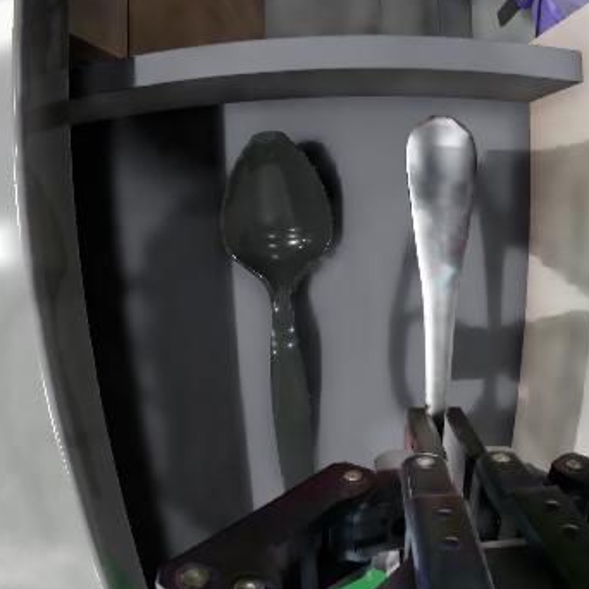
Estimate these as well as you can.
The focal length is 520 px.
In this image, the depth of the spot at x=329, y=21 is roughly 97.1 cm.
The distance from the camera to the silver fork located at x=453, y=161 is 14.4 cm.
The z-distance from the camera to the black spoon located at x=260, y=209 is 26.9 cm.
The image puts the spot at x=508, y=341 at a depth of 28.5 cm.
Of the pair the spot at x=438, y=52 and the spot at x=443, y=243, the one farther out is the spot at x=438, y=52.
